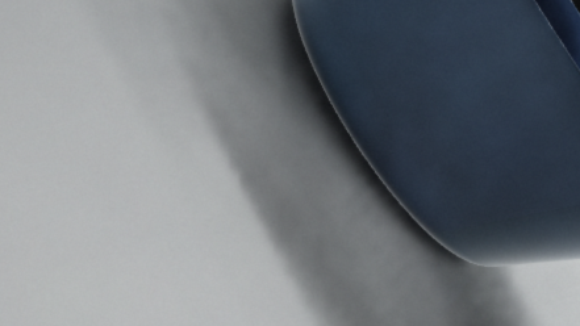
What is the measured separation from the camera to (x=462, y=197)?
267mm

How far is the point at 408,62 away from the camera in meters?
0.26

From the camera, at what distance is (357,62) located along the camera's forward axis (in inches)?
10.51

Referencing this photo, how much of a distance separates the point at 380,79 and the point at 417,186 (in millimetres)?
33

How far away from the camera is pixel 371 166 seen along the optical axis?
279 millimetres

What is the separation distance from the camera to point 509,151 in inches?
9.83

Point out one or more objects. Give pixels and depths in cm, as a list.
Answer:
- blue bowl (467, 25): 24.0 cm

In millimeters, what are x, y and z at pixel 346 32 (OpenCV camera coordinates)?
(16, -36, 269)

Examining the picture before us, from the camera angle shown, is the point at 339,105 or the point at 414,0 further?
the point at 339,105

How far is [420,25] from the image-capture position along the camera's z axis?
24.9 centimetres

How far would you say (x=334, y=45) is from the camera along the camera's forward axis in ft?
0.90

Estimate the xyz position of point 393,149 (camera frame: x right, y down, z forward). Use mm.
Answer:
(29, -4, 268)

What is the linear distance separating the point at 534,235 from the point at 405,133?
0.05m

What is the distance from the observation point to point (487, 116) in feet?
0.81

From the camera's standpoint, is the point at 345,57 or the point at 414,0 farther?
the point at 345,57

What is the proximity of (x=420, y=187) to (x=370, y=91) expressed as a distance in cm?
3.1

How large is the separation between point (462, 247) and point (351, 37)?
72 mm
